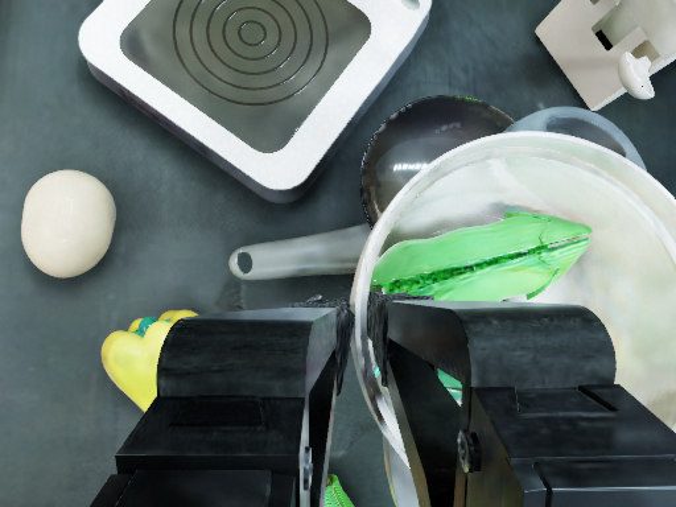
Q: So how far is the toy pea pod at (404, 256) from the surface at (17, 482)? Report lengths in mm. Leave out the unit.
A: 248
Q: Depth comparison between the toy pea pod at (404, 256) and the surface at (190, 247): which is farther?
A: surface at (190, 247)
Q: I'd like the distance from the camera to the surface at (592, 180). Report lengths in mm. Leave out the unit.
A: 141
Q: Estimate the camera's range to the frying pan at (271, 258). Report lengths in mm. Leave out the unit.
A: 226
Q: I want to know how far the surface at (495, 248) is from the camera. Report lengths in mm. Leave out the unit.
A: 155
